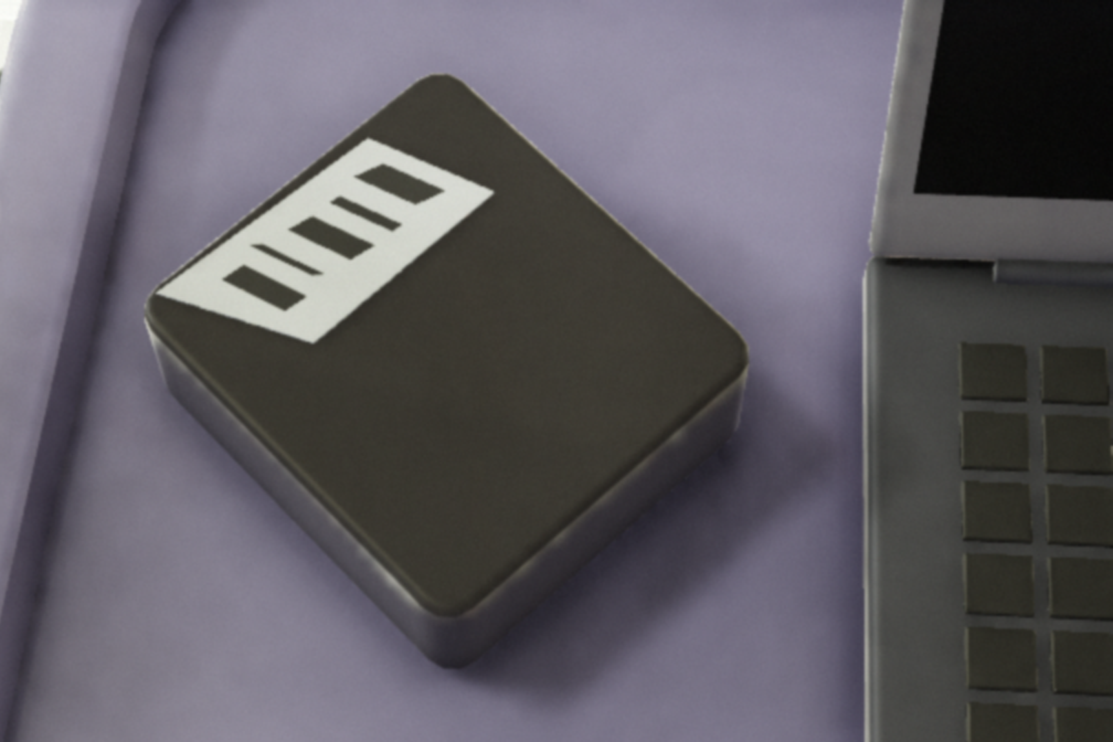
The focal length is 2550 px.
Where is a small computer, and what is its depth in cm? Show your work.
Location: (472, 426)
Edges: (282, 186), (621, 535)
Size in the image = √((621 - 282)² + (535 - 186)²) = 487 px
Physical size ≈ 11.5 cm
Distance from the camera = focal length · physical size / size in the image = 2550 · 11.5 / 487 = 60.2 cm
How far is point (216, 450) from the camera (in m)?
0.620
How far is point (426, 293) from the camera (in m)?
0.591
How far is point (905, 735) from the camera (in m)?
0.566
